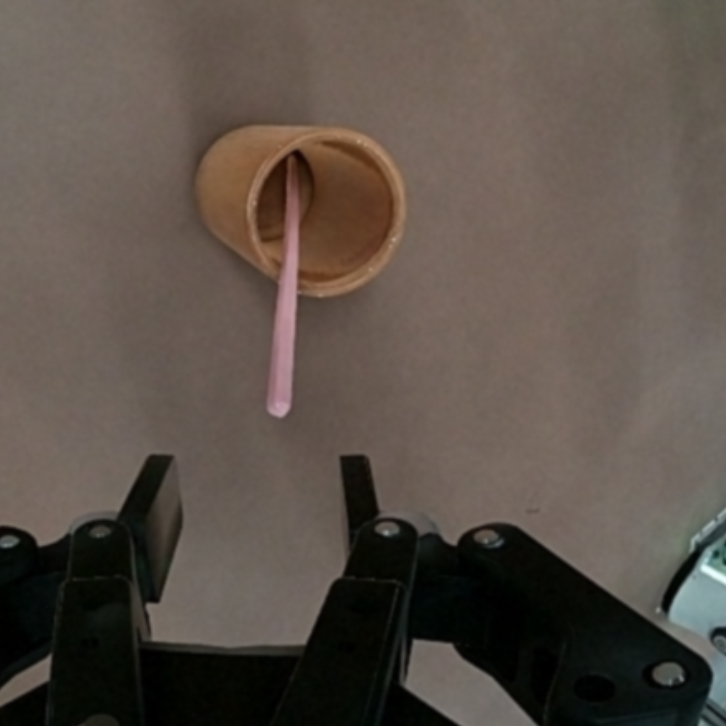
Query: Estimate the distance between the fingertips and pixel (521, 358).
A: 91.0 cm
B: 42.3 cm
Result: B
Query: Which ways, and how much each, should the gripper shift so its fingertips land on the pink chopstick at (275, 406)? I need it in cm.
Result: 0.1 cm right, then 0.3 cm up, then 5.9 cm forward
Query: What is the current distance between the fingertips and pixel (456, 315)?
A: 36.0 cm
B: 18.8 cm
C: 68.7 cm
D: 131.0 cm
Result: A
Query: By how much should the gripper move forward to bring its tips level with pixel (284, 491)?
A: 29.7 cm
B: 8.8 cm
C: 16.2 cm
D: 54.5 cm
Result: A
